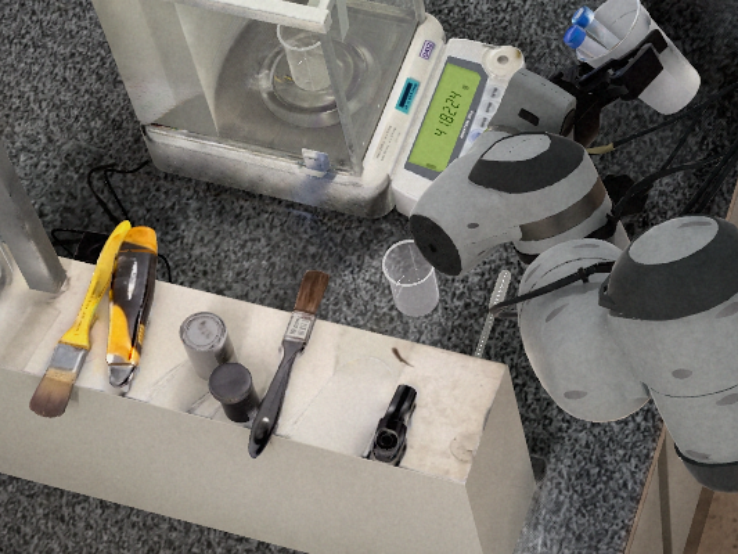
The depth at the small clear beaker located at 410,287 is 7 feet.
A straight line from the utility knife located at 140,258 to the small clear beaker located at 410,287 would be 1 foot long.
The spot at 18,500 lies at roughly 7 feet from the camera.
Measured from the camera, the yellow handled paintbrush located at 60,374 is 7 feet away.
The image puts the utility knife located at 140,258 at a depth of 7 feet.
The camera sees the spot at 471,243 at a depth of 7 feet.
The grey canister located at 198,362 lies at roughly 6 feet from the camera.
